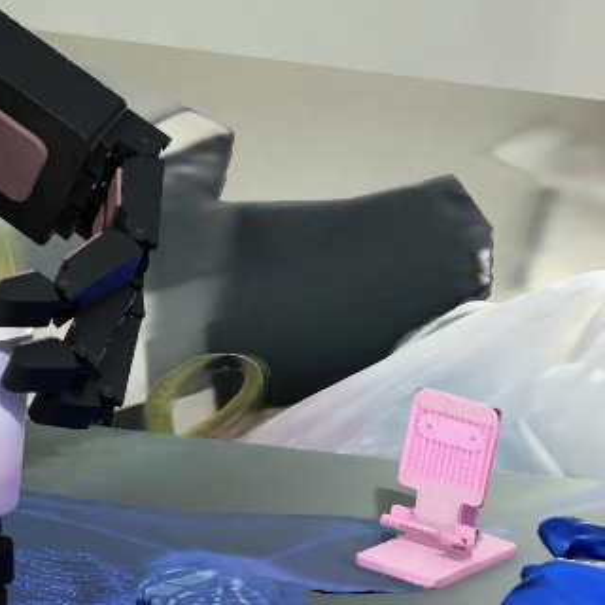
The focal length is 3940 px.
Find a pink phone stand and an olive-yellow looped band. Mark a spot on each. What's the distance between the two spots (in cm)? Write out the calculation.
Pink phone stand: pixel (443, 556), depth ≈ 274.3 cm
Olive-yellow looped band: pixel (214, 362), depth ≈ 369.9 cm
Gap in the image plane ≈ 15.5 cm
Depth gap = 369.9 − 274.3 = 95.6 cm
Distance = √(gap in the image plane² + depth gap²) = √(15.5² + 95.6²) = 96.8 cm
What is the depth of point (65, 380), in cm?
210.3
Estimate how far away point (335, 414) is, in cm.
353.1
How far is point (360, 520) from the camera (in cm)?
282.4
